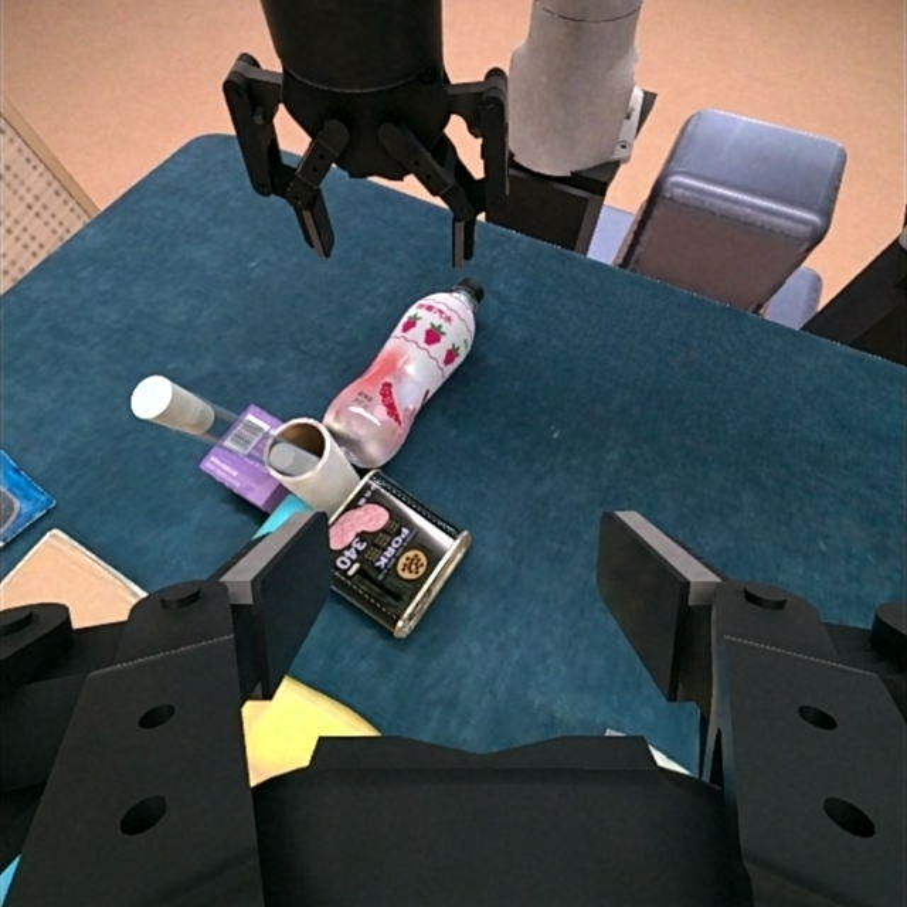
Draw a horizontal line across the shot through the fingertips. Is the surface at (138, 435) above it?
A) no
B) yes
B
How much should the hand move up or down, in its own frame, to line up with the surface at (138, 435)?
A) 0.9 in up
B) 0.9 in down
B
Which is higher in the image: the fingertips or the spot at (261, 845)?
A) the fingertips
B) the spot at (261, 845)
A
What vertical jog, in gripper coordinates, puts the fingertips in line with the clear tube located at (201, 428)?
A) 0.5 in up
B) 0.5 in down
A
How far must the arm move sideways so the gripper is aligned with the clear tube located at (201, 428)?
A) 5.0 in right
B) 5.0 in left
B
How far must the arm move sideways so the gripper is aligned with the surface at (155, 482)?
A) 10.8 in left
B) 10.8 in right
A
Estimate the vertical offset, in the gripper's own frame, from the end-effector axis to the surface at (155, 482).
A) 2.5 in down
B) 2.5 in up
A
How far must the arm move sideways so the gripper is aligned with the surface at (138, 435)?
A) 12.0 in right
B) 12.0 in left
B
